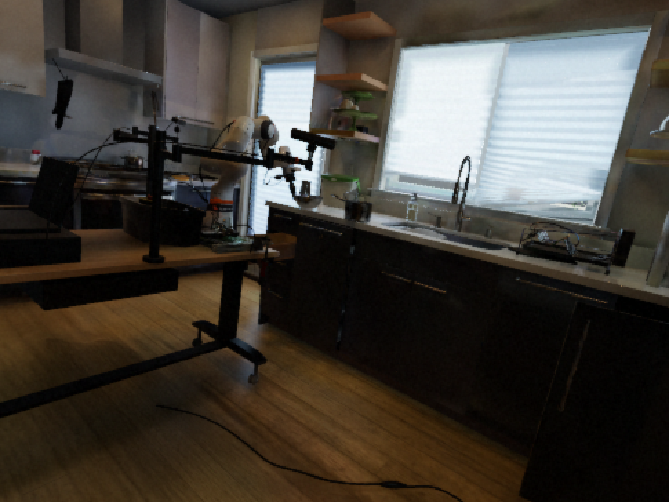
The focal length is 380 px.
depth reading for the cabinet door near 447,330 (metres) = 1.87
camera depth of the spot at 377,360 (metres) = 2.15
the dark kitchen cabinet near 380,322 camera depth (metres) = 2.12
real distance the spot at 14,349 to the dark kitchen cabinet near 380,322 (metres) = 2.01
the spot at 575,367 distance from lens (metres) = 1.23
